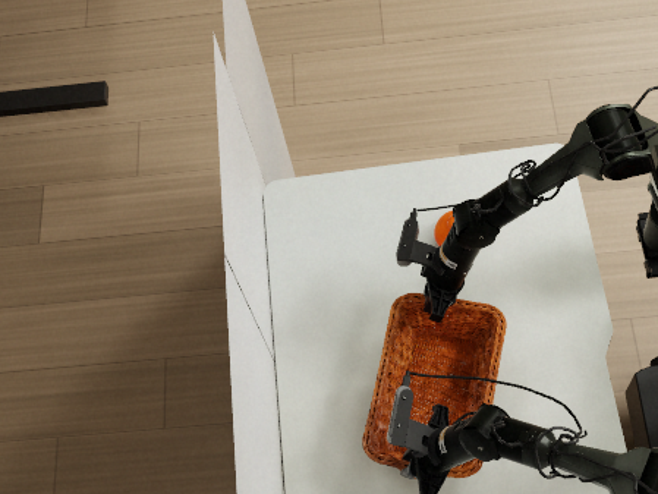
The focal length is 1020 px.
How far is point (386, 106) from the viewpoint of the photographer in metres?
2.938

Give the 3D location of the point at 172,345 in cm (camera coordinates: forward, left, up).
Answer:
(267.7, 41.3, -25.8)

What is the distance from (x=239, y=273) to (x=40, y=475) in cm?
127.8

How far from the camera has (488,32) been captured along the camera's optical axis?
9.892ft

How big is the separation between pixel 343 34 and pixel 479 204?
1638 mm

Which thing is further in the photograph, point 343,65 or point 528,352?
point 343,65

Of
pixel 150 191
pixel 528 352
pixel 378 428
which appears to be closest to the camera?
pixel 378 428

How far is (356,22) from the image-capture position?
3080mm

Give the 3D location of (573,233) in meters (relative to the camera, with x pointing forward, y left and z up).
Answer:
(1.881, -0.452, 0.025)

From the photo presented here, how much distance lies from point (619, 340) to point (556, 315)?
0.823 meters

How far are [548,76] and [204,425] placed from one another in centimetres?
138.2

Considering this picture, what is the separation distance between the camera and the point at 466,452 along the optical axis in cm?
145.8

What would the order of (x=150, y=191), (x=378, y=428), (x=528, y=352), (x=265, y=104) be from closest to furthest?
(x=378, y=428)
(x=528, y=352)
(x=265, y=104)
(x=150, y=191)

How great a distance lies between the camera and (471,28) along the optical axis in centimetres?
302.9

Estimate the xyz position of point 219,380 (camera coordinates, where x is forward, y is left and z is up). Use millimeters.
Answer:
(2621, 283, -343)

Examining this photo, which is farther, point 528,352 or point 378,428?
point 528,352

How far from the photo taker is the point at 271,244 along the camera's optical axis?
6.344ft

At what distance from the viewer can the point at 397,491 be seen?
5.599ft

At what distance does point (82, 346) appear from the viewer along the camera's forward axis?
106.32 inches

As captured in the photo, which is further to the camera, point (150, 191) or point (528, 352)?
point (150, 191)

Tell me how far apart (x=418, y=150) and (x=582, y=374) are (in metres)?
1.219

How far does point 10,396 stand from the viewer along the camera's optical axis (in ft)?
8.722

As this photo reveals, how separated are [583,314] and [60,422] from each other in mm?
1435
